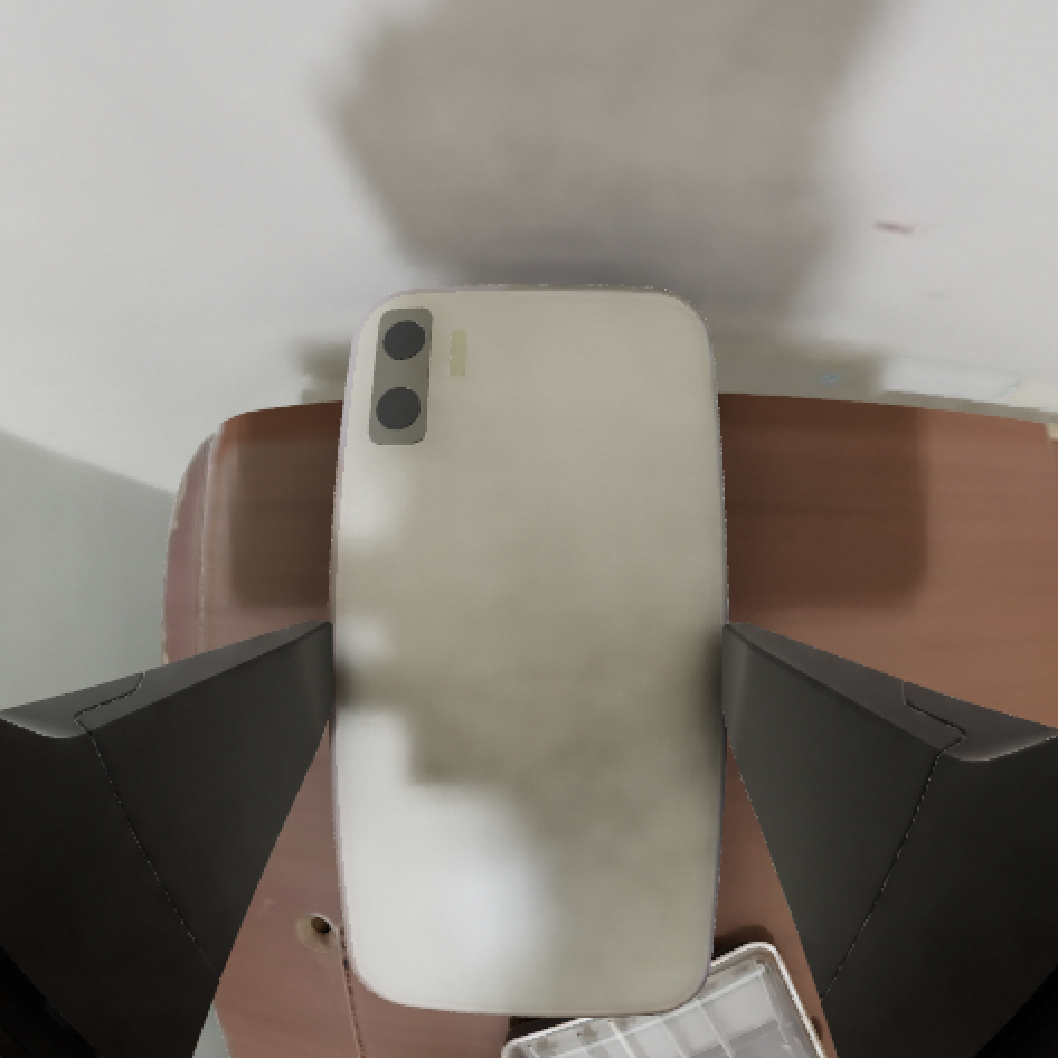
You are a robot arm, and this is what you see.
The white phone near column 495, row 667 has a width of 61 millimeters.
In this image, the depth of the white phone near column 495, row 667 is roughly 86 millimeters.
